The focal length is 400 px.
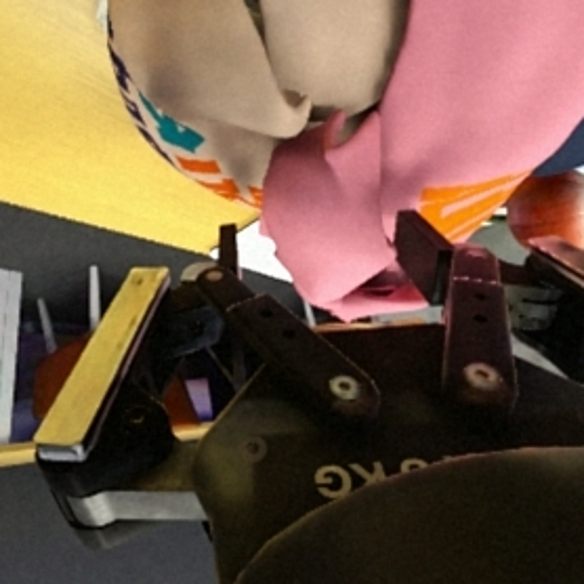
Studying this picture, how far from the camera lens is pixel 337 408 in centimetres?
7.5

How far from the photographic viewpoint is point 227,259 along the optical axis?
131 millimetres

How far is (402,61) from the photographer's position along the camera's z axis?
12.5 centimetres

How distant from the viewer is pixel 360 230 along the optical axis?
0.481 feet

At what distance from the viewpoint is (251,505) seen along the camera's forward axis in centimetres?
6.7

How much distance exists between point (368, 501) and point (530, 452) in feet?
0.058

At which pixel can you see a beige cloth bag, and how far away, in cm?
(185, 13), 10.3 cm

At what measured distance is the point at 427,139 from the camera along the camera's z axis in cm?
14.4

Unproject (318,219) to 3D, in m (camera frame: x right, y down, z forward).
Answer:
(0.006, -0.029, 0.149)

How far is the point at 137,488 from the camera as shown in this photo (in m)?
0.075

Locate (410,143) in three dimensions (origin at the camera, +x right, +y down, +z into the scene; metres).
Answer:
(0.039, -0.055, 0.144)

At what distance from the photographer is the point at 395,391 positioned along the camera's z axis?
87 mm
